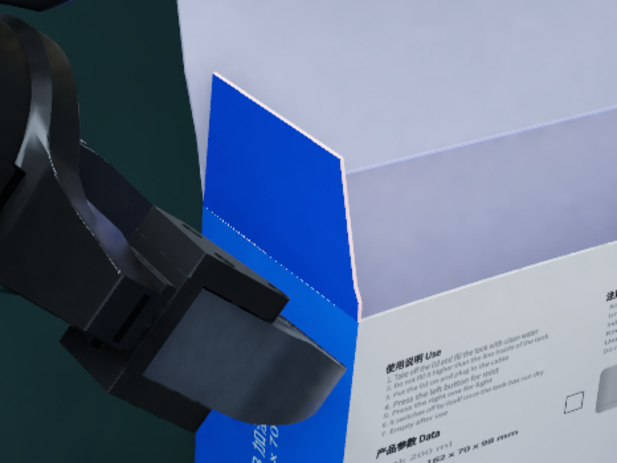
**Question:** Does the point at x=119, y=48 appear closer to the camera than the point at x=199, y=441 in this picture?
**Answer:** No

**Question:** Give the 3D distance separating the point at x=370, y=144 and the point at x=458, y=101. Report lengths in inches.
**Answer:** Taking depth into account, the point at x=370, y=144 and the point at x=458, y=101 are 1.3 inches apart.

**Question:** farther from camera: the point at x=146, y=131 than the point at x=370, y=144?
**Answer:** Yes

**Question:** What is the depth value of the point at x=434, y=3 (inches)?
**Answer:** From the lens, the point at x=434, y=3 is about 26.9 inches away.

